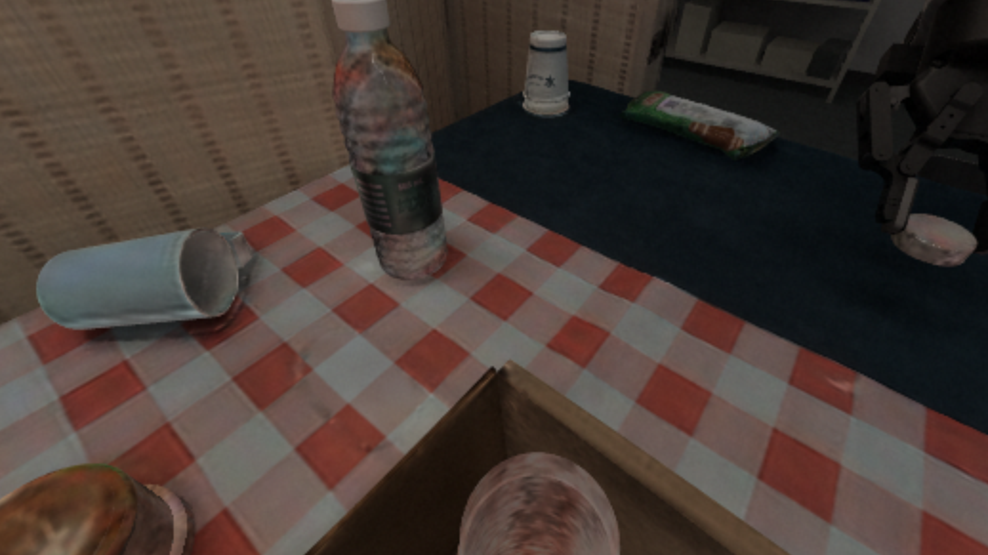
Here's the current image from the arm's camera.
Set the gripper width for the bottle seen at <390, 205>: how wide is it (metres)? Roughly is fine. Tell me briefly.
I'd put it at 0.06 m.
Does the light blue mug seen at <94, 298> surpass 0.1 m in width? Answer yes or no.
No.
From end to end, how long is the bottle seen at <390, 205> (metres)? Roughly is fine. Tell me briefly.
About 0.20 m.
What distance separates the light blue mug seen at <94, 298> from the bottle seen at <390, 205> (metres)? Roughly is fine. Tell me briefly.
That's roughly 0.22 m.
